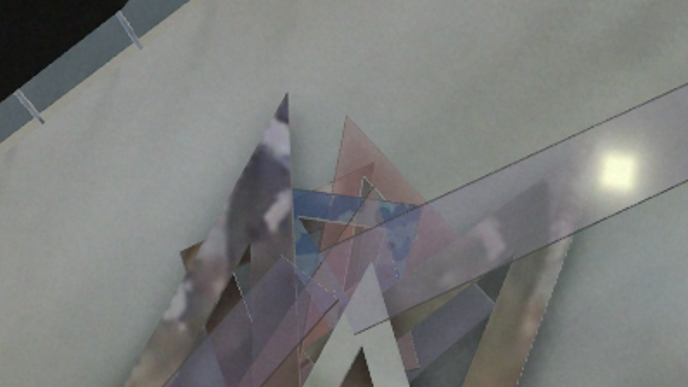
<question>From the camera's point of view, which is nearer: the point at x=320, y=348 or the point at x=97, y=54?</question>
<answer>the point at x=320, y=348</answer>
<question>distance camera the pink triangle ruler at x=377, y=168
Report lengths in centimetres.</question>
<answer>~41.3 cm</answer>
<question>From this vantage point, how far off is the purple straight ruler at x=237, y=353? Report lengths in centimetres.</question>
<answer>~38.0 cm</answer>
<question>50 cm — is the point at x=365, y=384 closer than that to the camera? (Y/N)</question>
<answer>Y</answer>
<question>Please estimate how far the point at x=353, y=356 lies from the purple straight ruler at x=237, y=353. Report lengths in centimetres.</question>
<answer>~4.1 cm</answer>
